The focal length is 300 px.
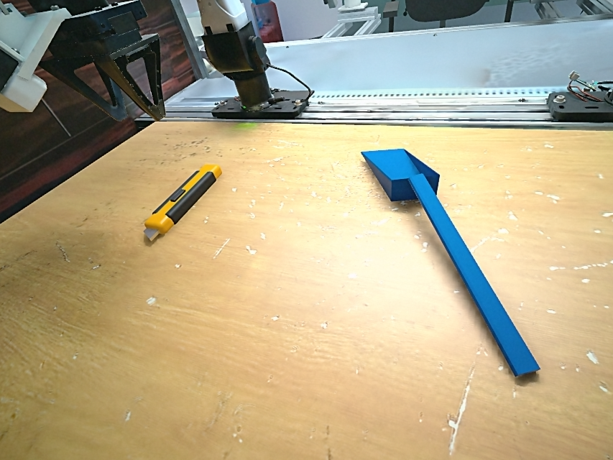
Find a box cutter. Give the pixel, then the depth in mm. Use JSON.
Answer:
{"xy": [164, 210], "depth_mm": 406}

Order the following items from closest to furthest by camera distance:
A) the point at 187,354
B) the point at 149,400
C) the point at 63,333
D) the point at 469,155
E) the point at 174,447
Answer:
the point at 174,447 < the point at 149,400 < the point at 187,354 < the point at 63,333 < the point at 469,155

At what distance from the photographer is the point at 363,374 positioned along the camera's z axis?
22.5 cm

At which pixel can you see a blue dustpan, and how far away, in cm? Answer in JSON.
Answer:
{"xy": [398, 182], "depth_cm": 33.2}

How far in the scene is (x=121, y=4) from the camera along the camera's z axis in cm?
28.0

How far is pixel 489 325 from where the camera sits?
0.714ft

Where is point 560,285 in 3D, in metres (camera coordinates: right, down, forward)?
(0.218, 0.048, 0.238)

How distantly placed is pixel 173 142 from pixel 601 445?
67.6cm

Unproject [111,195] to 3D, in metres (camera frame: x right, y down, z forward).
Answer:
(-0.302, -0.054, 0.493)

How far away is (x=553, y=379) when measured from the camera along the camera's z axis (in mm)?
193

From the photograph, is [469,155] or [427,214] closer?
[427,214]

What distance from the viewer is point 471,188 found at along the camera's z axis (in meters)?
0.344

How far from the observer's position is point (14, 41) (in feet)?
0.836

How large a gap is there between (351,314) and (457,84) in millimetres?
510

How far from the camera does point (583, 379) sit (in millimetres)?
189

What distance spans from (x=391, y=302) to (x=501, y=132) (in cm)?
33.2

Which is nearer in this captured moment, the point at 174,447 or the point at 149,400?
the point at 174,447

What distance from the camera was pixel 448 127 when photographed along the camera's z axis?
1.483 feet

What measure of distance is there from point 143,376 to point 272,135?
412mm
